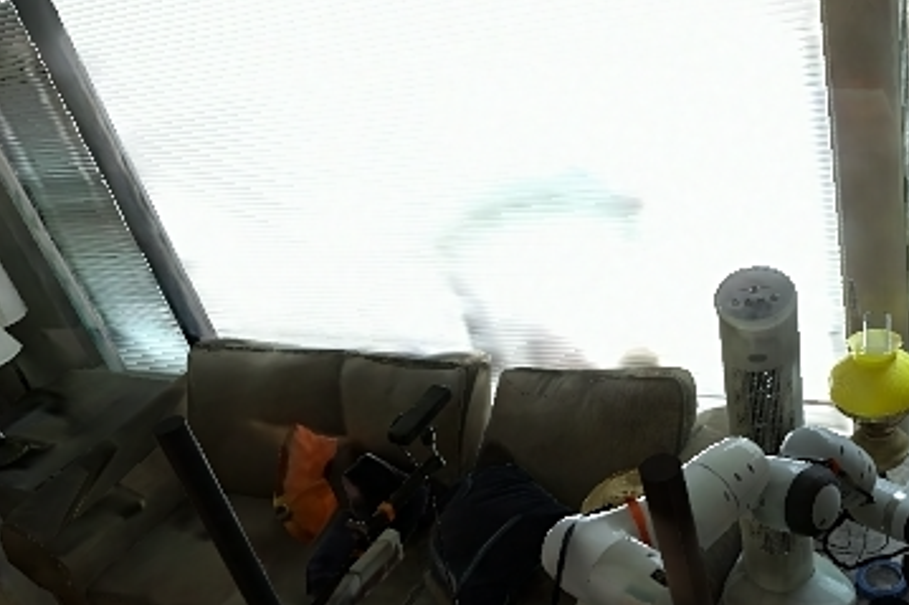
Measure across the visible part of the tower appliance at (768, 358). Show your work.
Physical size ≈ 13.8 cm
Edge pixels: (720, 361), (800, 357)
Size in the image = sqrt((800 - 720)^2 + (361 - 357)^2) = 80 px
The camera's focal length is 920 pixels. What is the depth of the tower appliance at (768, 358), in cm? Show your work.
Distance from the camera = focal length * physical size / size in the image = 920 * 13.8 / 80 = 158.7 cm
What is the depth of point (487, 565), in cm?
222.0
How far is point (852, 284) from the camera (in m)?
2.204
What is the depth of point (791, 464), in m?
1.397
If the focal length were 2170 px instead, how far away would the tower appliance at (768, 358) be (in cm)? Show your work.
Distance from the camera = focal length * physical size / size in the image = 2170 * 13.8 / 80 = 374.3 cm
